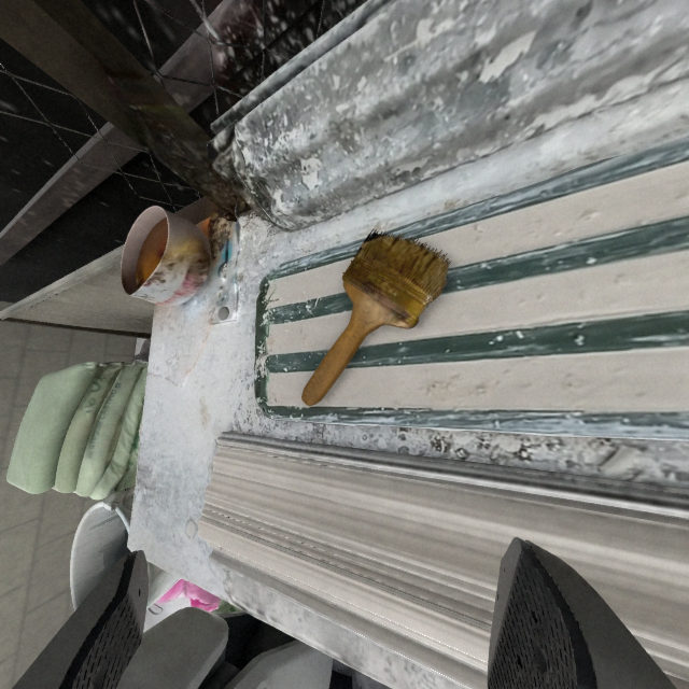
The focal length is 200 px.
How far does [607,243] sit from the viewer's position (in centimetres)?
16.2

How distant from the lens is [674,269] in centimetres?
14.7

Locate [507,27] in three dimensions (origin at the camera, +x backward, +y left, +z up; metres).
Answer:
(-0.155, -0.124, 0.240)

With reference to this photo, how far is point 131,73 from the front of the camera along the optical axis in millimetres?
244

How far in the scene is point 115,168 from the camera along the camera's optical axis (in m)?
0.534

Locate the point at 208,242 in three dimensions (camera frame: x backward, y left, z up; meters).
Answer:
(-0.403, 0.269, 0.201)

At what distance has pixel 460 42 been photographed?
16.3cm

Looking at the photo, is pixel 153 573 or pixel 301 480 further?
pixel 153 573

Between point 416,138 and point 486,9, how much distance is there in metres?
0.077

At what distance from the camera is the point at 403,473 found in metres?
0.212

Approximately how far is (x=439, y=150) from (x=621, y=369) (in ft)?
0.866

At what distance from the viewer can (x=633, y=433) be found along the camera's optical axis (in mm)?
149

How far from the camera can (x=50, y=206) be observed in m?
0.641

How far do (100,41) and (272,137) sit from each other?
207mm

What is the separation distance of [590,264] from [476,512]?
0.754 ft

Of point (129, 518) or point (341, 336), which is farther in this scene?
point (129, 518)
